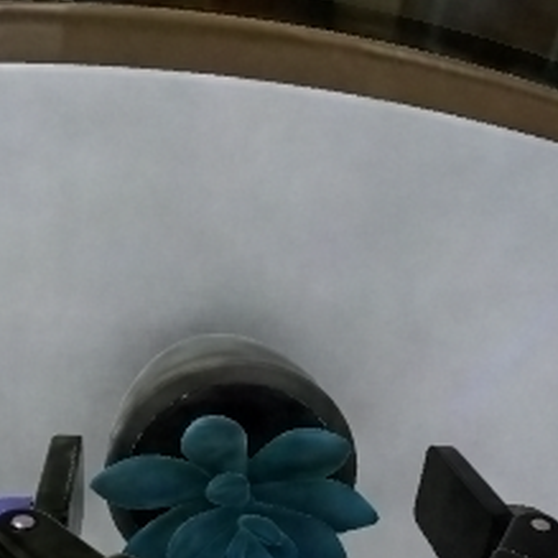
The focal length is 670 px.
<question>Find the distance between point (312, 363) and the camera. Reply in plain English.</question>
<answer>Estimated at 8.1 inches.</answer>
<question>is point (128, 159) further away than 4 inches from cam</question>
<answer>yes</answer>
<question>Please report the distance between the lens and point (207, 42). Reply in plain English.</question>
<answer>It's about 8.5 inches away.</answer>
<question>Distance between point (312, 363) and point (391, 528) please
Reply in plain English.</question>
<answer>They're about 2.8 inches apart.</answer>
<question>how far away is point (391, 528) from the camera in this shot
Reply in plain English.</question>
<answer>Close to 8.9 inches.</answer>
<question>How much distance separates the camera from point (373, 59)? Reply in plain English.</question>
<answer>The camera is 9.0 inches from point (373, 59).</answer>
